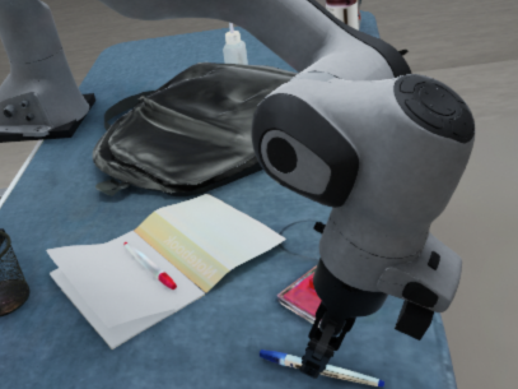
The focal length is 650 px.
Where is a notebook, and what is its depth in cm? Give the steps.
Location: (208, 246)
Edge pixels: (73, 303), (234, 208)
Span in pixels = √((234 - 73)² + (303 - 208)²) = 187 px
Physical span ≈ 29.0 cm
Depth = focal length × physical span / span in pixels = 650 × 29.0 / 187 = 100.8 cm
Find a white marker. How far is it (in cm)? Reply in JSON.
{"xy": [367, 379], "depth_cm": 72.4}
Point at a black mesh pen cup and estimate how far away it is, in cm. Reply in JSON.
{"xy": [15, 297], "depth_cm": 95.1}
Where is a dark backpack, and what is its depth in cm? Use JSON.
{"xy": [176, 149], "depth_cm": 114.5}
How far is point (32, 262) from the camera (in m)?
1.020
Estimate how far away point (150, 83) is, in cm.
149.7
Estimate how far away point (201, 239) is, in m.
0.968
